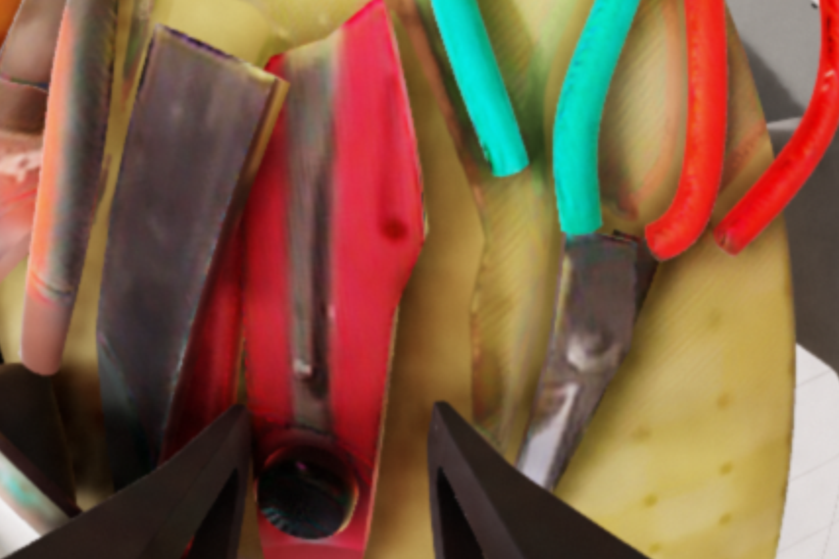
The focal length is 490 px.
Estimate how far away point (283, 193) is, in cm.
9.5
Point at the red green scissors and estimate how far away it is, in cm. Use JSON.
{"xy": [577, 385], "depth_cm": 9.9}
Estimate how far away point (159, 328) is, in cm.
9.5
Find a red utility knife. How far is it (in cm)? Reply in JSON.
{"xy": [302, 383], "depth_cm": 10.5}
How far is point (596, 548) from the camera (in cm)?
4.9
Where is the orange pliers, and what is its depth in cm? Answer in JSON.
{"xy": [55, 155], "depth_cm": 8.0}
